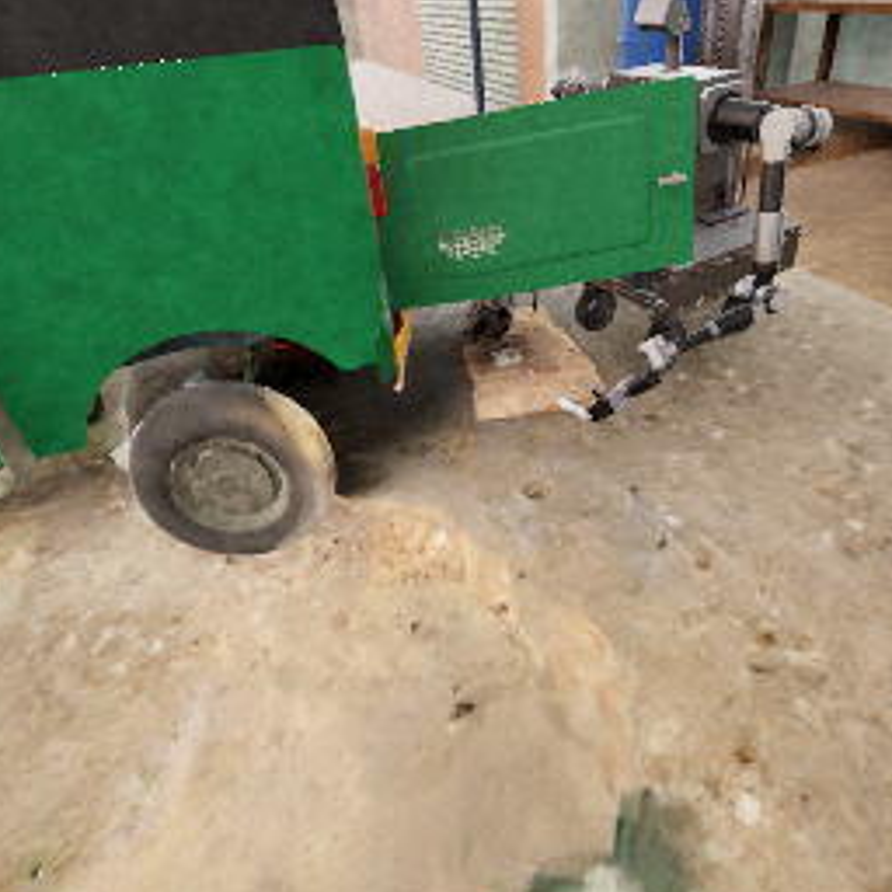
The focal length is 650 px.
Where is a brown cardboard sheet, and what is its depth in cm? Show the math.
Location: (510, 374)
Edges: (470, 372), (581, 352)
Size in pixels = sqrt((581 - 470)^2 + (372 - 352)^2) = 113 px
Physical size: about 36.8 cm
Depth = focal length * physical size / size in pixels = 650 * 36.8 / 113 = 211.7 cm
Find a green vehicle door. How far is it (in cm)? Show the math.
Location: (559, 165)
Edges: (527, 104), (559, 285)
Size in pixels = sqrt((559 - 527)^2 + (285 - 104)^2) = 184 px
Physical size: about 41.2 cm
Depth = focal length * physical size / size in pixels = 650 * 41.2 / 184 = 145.5 cm
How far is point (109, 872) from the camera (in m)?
1.028
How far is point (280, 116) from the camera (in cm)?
111.3
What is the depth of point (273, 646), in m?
1.361
